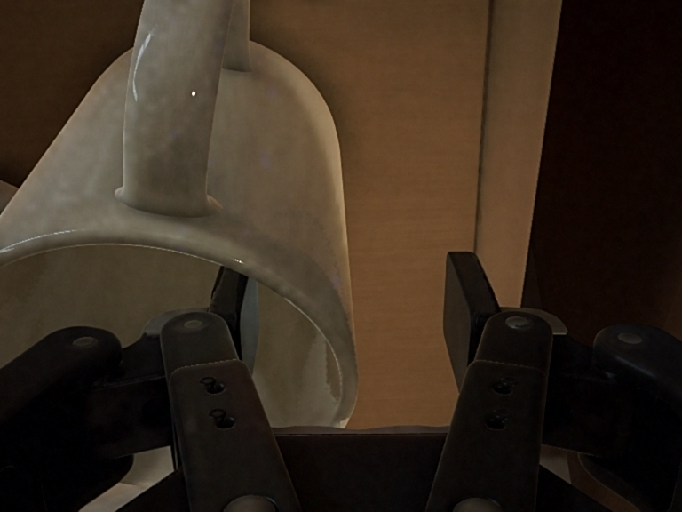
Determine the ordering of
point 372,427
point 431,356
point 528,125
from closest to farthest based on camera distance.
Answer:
point 528,125 < point 431,356 < point 372,427

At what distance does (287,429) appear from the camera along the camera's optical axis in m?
0.111

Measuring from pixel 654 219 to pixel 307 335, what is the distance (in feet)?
0.683

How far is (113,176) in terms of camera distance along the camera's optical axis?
0.496ft

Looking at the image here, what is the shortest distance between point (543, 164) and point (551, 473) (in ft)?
1.817

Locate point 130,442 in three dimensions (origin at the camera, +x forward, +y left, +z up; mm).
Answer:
(134, 37, -33)

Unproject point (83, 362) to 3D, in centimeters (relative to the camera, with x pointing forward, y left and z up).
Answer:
(12.5, 4.2, -1.7)

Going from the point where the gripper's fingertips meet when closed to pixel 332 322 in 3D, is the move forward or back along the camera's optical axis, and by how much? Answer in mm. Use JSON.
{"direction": "back", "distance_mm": 30}

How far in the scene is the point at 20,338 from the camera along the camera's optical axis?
0.193 meters

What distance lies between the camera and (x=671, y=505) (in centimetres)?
12.0

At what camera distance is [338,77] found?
0.225 meters

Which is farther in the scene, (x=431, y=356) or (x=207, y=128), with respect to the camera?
(x=431, y=356)

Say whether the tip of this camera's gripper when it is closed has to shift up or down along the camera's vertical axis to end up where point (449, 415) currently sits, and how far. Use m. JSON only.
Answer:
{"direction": "down", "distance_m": 0.065}

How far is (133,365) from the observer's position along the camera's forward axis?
133 millimetres

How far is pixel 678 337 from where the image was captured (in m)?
0.367

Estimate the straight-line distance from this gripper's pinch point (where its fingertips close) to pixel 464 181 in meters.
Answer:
0.083

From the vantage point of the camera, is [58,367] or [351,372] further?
[351,372]

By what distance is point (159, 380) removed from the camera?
13.2 centimetres

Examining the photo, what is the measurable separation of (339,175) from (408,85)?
39mm

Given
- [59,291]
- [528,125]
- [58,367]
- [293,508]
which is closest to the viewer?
[293,508]

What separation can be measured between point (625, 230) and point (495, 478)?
32.8cm

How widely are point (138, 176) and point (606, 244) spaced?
0.344 meters

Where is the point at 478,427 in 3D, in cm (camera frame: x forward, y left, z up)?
(9.9, -1.8, -2.2)

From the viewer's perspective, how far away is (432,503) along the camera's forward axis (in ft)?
0.283

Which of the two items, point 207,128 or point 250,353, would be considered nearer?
point 207,128

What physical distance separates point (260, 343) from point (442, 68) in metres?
0.097

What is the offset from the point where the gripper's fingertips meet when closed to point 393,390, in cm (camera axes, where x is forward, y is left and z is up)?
(14.9, -2.0, -5.2)
